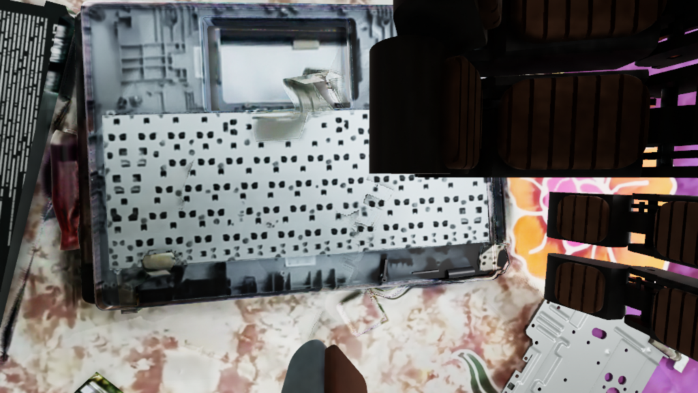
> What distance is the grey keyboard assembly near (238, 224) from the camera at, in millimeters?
Somewhere near 220 mm.
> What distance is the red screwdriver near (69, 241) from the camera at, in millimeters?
Somewhere near 220 mm.
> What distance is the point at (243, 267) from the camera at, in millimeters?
Somewhere near 225 mm.
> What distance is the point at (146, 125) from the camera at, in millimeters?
Somewhere near 214 mm.
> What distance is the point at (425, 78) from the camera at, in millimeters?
Somewhere near 42 mm.
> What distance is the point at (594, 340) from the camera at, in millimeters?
Somewhere near 274 mm.
